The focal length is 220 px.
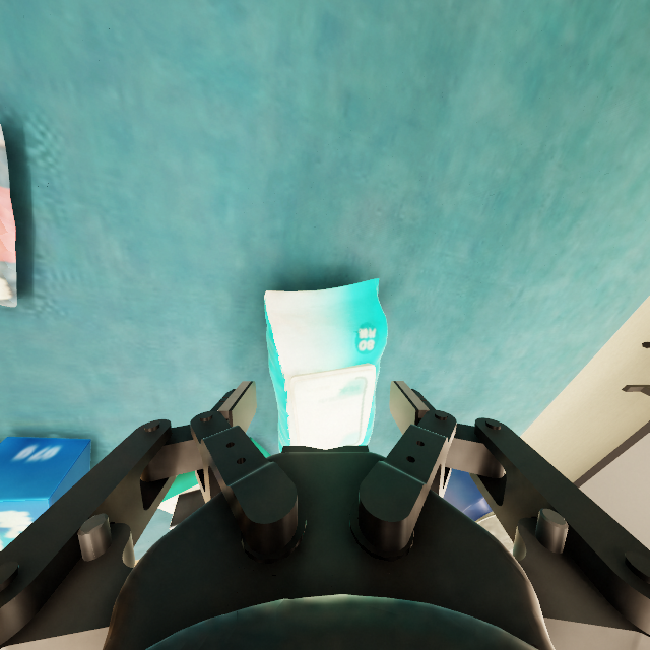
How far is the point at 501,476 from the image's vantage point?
0.088m

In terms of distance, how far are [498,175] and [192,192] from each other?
8.85 inches

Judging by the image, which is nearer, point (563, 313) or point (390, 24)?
point (390, 24)

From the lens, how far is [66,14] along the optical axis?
3.80 inches

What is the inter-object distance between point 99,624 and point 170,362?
169 millimetres

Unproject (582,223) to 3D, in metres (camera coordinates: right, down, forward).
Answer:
(0.255, -0.100, 0.220)

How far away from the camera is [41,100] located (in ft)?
0.347

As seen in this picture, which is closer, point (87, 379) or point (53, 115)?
point (53, 115)

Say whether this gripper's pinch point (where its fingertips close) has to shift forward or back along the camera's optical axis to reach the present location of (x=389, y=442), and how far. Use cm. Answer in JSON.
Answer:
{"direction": "forward", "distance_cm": 18.3}

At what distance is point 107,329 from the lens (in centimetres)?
16.1

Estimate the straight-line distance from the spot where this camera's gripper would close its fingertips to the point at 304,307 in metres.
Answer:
0.059

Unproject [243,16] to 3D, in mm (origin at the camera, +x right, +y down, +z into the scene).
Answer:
(-40, -150, 108)

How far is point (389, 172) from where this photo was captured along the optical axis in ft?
0.514

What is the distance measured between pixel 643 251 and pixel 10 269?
0.570 m

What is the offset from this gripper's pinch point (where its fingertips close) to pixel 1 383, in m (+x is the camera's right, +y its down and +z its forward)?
(-0.234, -0.001, 0.014)

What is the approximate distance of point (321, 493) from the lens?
0.062 meters

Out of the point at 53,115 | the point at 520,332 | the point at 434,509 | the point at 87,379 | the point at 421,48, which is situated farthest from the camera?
the point at 520,332

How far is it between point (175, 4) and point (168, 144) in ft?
0.179

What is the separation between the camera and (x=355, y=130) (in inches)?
5.53

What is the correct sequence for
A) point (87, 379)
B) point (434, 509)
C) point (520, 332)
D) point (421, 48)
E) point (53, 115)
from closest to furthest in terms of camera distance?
1. point (434, 509)
2. point (53, 115)
3. point (421, 48)
4. point (87, 379)
5. point (520, 332)

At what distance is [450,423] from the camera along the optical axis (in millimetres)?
92

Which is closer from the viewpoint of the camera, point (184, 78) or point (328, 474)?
point (328, 474)

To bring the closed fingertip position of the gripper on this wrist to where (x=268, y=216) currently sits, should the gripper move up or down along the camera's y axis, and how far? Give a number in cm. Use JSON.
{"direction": "up", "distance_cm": 11.7}

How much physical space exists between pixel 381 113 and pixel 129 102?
138 millimetres

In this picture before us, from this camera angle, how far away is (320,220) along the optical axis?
16.1 cm

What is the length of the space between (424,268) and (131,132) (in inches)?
8.47

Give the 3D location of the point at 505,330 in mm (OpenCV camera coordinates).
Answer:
(219, 7, 271)
